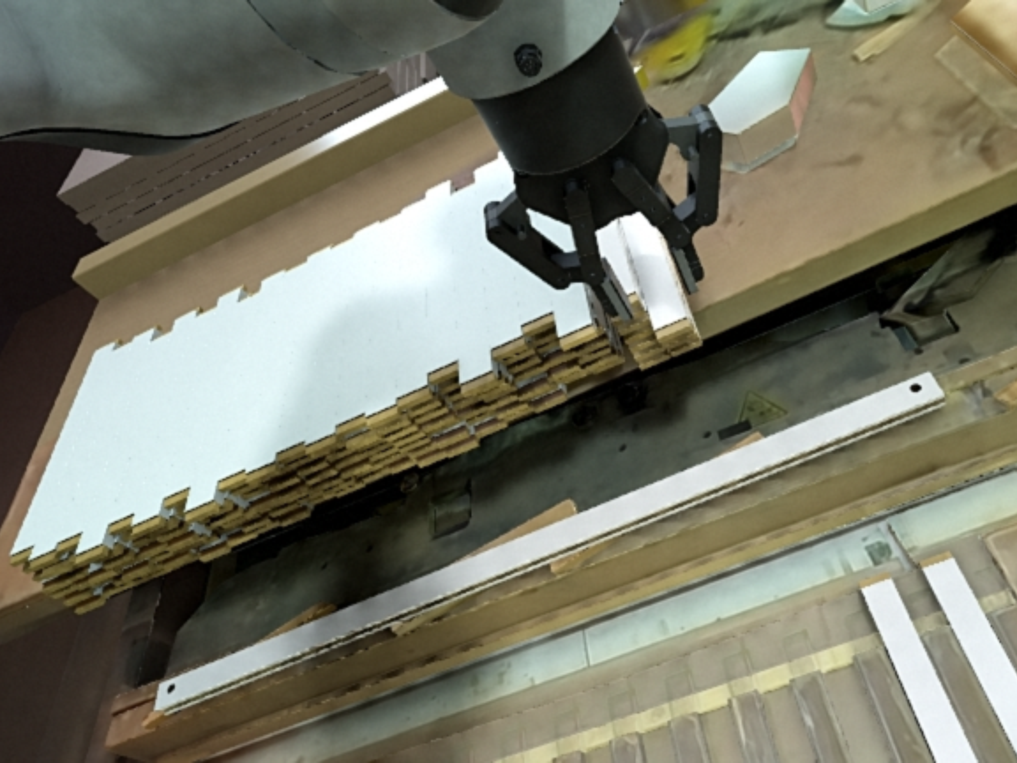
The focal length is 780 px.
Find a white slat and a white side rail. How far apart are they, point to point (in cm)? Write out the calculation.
White slat: pixel (670, 320), depth ~ 50.2 cm
White side rail: pixel (781, 458), depth ~ 56.1 cm
Offset in the image plane ~ 12.6 cm
Depth offset = 56.1 - 50.2 = 5.9 cm
Straight-line distance = sqrt(offset in the image plane**2 + depth offset**2) = sqrt(12.6**2 + 5.9**2) = 13.9 cm
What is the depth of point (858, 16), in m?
0.718
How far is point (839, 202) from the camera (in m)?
0.578
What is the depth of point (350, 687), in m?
0.671
